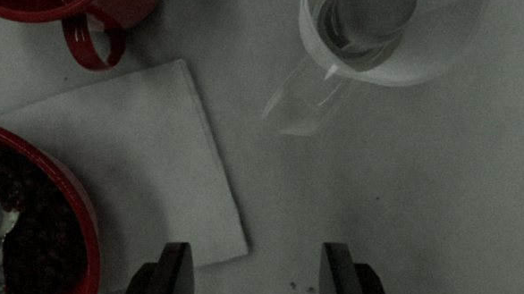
[request] I need the approach-axis distance from the fingertips to the grey shaker at pixel (379, 14).
Options: 1.6 in | 3.5 in
[reply] 3.5 in
[request] Point (423, 175): how far in front of the fingers, along the direction the hand points?
Options: 2.4 in | 0.5 in | 1.1 in | 5.3 in
[reply] 5.3 in
[request] From the hand camera, give the grey shaker at pixel (379, 14)'s vertical offset from the gripper centerline.
Options: up: 2.5 in | down: 2.5 in
[reply] up: 2.5 in
[request] How far left or right should I steer the arm to line up with the grey shaker at pixel (379, 14)?
Options: left: 2.1 in | right: 2.1 in
[reply] right: 2.1 in
